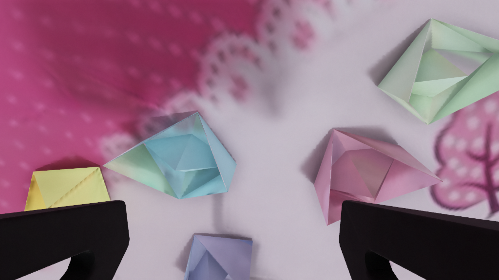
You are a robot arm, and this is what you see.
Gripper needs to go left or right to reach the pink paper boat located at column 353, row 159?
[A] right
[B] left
[A] right
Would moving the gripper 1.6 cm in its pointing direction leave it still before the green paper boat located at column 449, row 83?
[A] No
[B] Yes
[B] Yes
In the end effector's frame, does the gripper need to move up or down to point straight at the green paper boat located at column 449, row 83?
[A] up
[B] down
[A] up
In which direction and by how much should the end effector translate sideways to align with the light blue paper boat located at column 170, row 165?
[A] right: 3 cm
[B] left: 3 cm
[B] left: 3 cm
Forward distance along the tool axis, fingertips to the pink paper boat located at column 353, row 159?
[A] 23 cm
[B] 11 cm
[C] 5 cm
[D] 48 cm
[C] 5 cm
